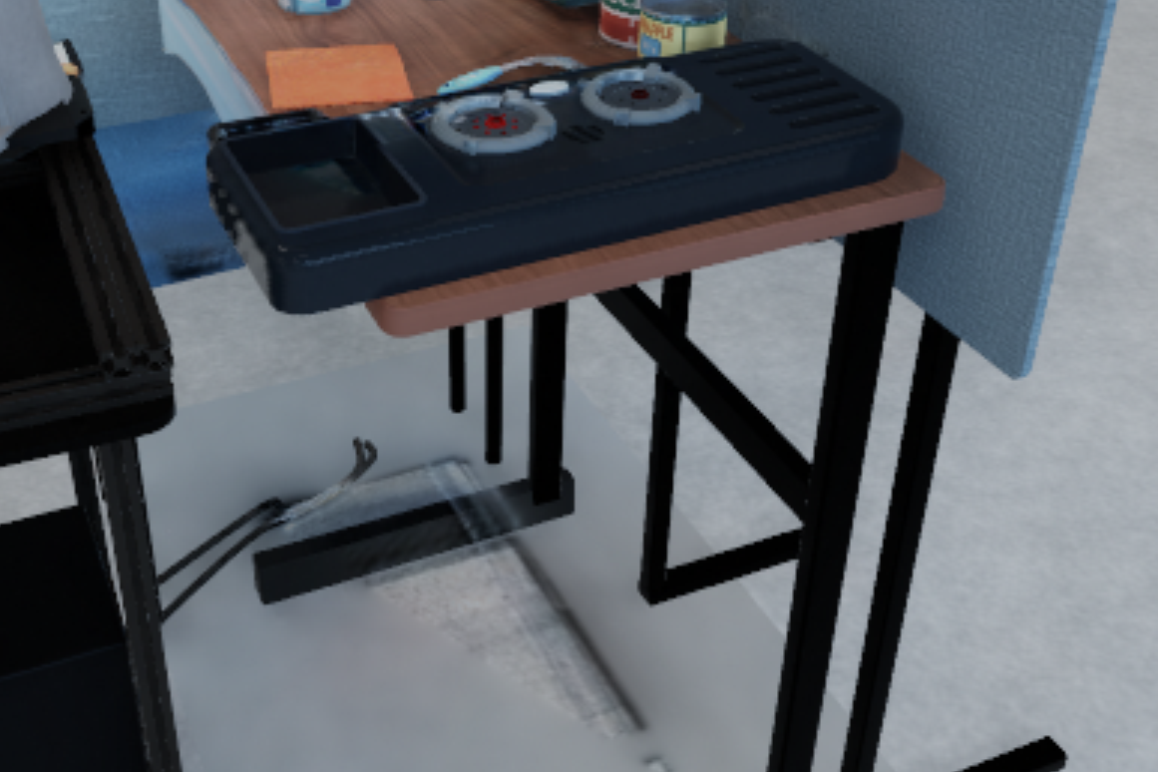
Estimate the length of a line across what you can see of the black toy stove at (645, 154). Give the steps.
True size ~ 47.0 cm
Endpoints: (222, 225), (903, 112)
Size in pixels = sqrt((903 - 222)**2 + (225 - 112)**2) = 690 px
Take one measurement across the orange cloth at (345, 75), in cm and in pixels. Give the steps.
True size ~ 10.5 cm
Endpoints: (269, 80), (403, 72)
Size in pixels = sqrt((403 - 269)**2 + (80 - 72)**2) = 134 px
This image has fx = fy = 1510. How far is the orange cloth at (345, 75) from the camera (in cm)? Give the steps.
Distance from the camera = focal length * true size / size in pixels = 1510 * 10.5 / 134 = 118.3 cm
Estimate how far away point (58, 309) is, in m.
0.975
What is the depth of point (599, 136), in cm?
101.6
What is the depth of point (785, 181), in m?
1.009
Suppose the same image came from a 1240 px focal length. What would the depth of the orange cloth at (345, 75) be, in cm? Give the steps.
Distance from the camera = focal length * true size / size in pixels = 1240 * 10.5 / 134 = 97.2 cm
